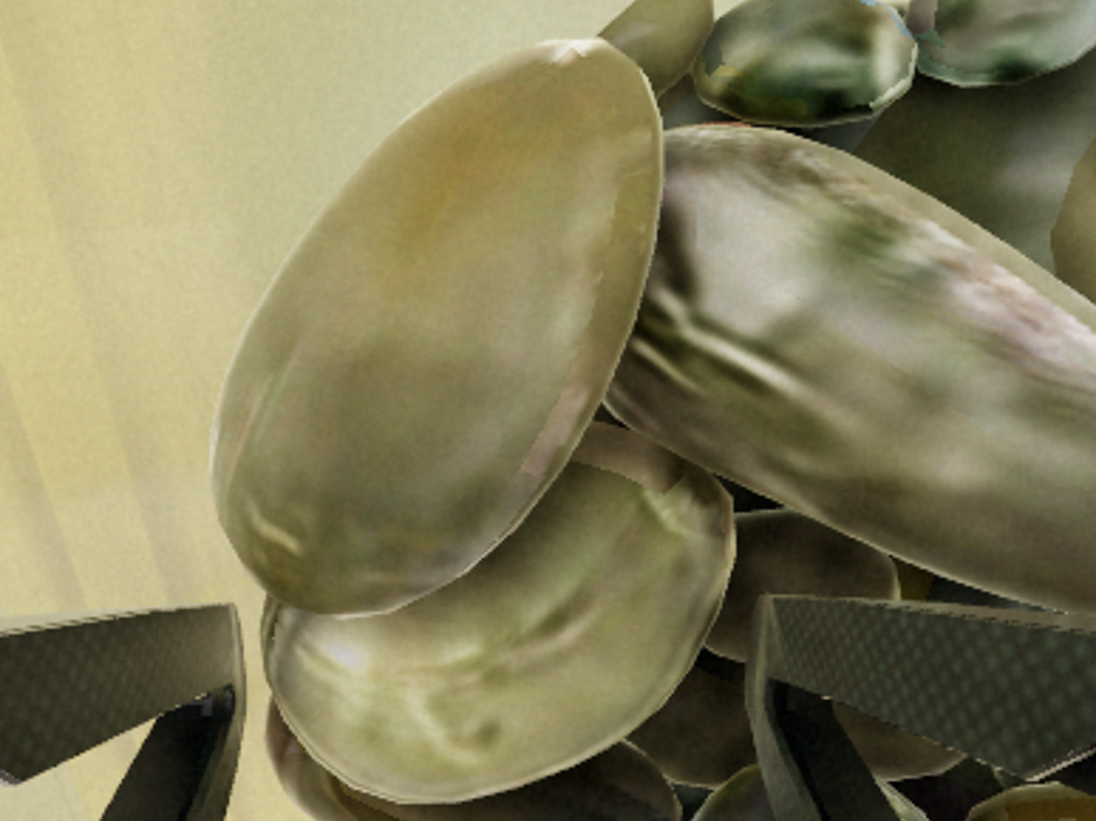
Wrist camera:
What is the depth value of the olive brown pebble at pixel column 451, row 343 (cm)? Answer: 7.0 centimetres
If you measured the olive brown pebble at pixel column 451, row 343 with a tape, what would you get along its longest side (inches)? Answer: 2.4 inches
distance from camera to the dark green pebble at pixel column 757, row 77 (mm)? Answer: 82 millimetres
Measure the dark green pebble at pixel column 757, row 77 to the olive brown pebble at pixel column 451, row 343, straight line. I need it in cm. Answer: 4.5 centimetres
